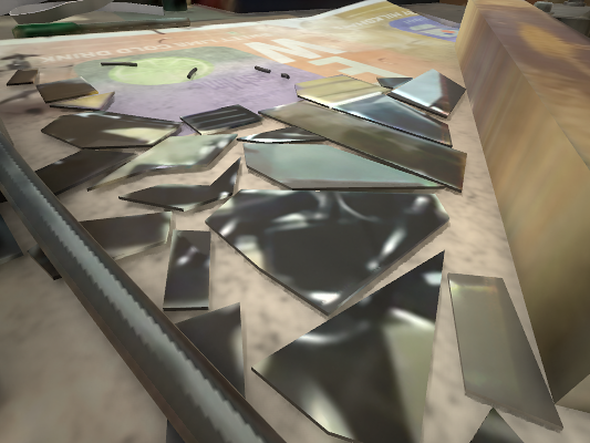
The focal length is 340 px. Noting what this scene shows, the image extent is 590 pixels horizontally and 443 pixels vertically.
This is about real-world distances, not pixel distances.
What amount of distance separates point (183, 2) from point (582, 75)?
44.2 cm

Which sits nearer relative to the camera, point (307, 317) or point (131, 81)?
point (307, 317)

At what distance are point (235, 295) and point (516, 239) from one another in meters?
0.069

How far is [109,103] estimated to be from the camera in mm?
155

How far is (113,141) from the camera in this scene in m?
0.120

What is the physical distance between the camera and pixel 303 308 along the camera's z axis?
7.0 cm

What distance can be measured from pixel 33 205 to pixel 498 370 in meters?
0.098

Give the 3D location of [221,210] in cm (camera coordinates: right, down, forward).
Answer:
(-2.0, -0.3, 9.0)

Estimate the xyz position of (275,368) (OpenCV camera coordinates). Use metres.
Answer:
(-0.003, 0.025, 0.057)

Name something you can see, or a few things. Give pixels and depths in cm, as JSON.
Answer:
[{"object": "brownish flat strip", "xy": [306, 117], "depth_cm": 14.5}, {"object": "dark rectangular shard", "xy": [188, 265], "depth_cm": 7.4}, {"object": "dark reflective shard", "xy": [295, 241], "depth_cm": 8.2}]

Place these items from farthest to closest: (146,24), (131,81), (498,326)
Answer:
(146,24) → (131,81) → (498,326)

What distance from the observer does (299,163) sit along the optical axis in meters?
0.113

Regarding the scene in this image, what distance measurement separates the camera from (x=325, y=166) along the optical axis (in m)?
0.112

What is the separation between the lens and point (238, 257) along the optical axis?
80 millimetres

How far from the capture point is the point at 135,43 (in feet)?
0.816

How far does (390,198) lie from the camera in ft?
0.324

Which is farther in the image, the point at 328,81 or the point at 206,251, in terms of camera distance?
the point at 328,81

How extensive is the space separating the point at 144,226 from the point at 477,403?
0.257ft
